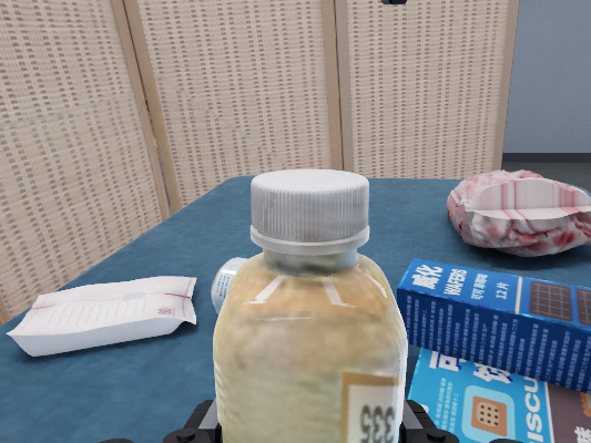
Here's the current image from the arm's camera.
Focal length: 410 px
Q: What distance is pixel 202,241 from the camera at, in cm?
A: 62.9 centimeters.
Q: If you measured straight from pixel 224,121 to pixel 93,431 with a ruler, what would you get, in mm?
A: 907 millimeters.
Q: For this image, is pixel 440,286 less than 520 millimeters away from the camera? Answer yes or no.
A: Yes.
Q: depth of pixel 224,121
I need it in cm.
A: 111.6 centimeters.
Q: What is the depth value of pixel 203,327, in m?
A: 0.428 meters.
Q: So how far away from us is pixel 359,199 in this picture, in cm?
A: 11.5 centimeters.
